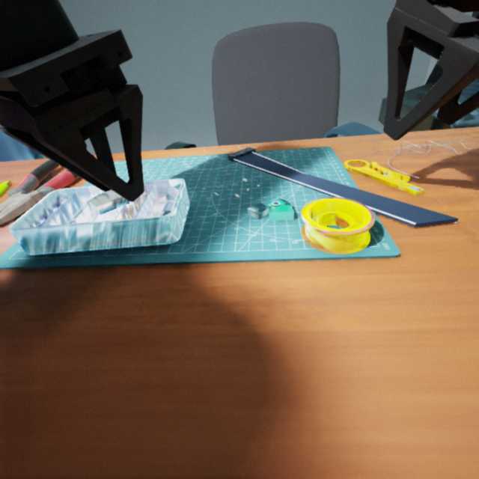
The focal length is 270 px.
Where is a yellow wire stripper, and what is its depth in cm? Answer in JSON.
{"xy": [377, 172], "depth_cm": 27.5}
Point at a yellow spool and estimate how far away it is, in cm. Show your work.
Pixel: (357, 230)
Edges: (303, 225), (372, 225)
Size in pixels = 372 - 303 = 69 px
Actual size ~ 4.5 cm
Distance from the camera = focal length * actual size / size in pixels = 270 * 4.5 / 69 = 17.6 cm
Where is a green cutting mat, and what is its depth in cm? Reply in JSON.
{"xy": [267, 241], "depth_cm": 20.1}
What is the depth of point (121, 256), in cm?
20.2
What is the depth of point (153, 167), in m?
0.348
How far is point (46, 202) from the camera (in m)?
0.242
